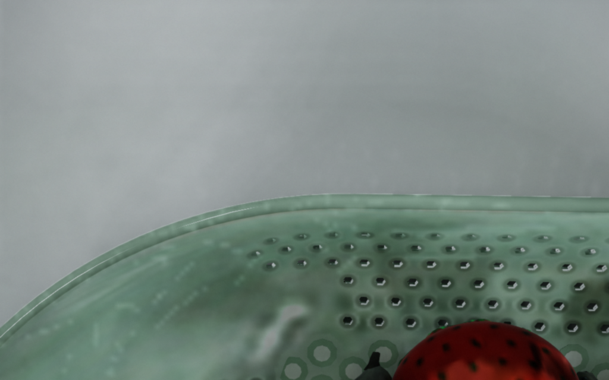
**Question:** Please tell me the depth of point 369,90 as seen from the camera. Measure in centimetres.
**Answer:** 21.3 cm

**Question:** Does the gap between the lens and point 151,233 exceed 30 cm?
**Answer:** No

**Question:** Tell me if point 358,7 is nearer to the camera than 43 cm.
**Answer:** Yes

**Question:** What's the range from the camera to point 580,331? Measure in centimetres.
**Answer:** 20.3 cm

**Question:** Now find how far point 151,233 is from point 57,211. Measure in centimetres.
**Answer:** 11.5 cm

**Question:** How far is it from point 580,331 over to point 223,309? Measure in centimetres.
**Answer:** 10.2 cm

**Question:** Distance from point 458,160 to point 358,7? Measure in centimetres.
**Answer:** 5.5 cm

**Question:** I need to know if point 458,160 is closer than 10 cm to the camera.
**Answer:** No

